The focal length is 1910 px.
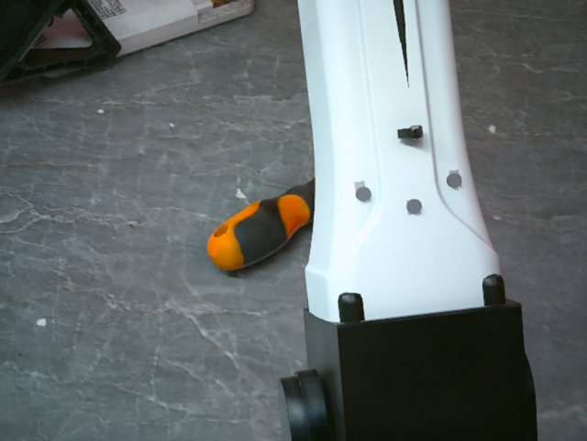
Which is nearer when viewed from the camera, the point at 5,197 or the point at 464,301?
the point at 464,301

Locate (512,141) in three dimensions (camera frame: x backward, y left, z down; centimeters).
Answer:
(-98.6, -11.3, -4.1)

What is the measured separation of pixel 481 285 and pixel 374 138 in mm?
64

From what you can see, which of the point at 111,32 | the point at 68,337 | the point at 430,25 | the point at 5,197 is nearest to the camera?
the point at 430,25

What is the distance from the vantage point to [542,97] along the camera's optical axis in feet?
3.314

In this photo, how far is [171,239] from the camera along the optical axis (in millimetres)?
931

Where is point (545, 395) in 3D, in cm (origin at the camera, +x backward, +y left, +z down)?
(-86.7, -11.4, 7.9)

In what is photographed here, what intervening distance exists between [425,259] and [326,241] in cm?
3.6

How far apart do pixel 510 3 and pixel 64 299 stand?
323 millimetres

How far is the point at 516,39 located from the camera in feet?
3.425

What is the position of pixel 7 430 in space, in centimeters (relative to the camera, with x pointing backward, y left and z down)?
(-84.6, 12.6, 9.3)

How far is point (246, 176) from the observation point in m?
0.963

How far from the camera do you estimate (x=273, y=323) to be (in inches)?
35.18

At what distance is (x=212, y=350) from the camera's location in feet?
2.891

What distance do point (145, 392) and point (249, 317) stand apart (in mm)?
66

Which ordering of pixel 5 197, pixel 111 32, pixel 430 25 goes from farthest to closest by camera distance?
pixel 111 32
pixel 5 197
pixel 430 25

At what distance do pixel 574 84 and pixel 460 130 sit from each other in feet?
1.211

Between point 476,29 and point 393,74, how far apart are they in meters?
0.405

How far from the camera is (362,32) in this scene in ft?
2.136

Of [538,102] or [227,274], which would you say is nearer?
[227,274]

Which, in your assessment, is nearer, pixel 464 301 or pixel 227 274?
pixel 464 301

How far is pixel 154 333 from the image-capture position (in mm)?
887

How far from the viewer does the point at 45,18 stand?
3.101 ft
